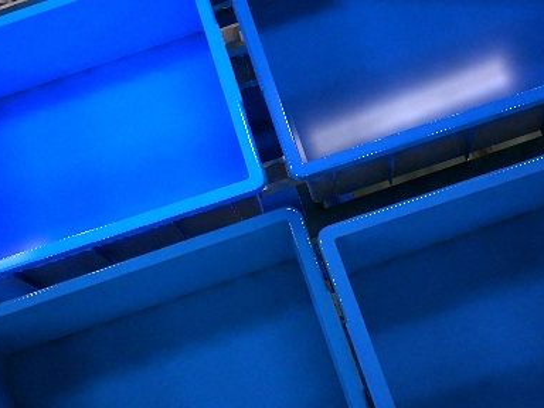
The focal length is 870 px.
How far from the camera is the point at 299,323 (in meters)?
1.176

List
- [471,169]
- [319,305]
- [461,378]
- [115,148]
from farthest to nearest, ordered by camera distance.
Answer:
[115,148] → [471,169] → [461,378] → [319,305]

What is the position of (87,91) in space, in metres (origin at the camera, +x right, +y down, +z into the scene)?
(-0.283, -0.173, 1.327)

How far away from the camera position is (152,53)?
1334 mm

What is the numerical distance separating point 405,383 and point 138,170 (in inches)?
19.14

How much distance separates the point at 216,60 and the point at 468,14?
40.6 centimetres

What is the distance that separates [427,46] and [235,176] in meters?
0.340

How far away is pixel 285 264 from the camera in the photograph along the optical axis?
3.950 ft

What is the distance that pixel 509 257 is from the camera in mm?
1170

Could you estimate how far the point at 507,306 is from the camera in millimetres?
1150

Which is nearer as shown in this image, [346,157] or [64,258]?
[346,157]

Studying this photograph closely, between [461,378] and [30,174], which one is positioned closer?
[461,378]

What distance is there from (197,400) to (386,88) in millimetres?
516

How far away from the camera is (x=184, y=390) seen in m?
1.166

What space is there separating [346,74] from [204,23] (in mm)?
245

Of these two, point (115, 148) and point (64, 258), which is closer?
point (64, 258)

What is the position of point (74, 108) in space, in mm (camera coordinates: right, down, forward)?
(-301, -146, 1320)

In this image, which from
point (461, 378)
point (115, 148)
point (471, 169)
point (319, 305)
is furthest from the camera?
point (115, 148)

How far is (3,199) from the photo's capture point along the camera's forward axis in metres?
1.287

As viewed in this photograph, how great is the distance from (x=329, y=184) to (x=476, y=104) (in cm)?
25.5

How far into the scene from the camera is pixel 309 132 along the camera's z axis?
4.137 feet

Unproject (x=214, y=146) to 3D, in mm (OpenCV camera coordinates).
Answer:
(-84, -84, 1272)

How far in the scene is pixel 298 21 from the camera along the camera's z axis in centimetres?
132.0
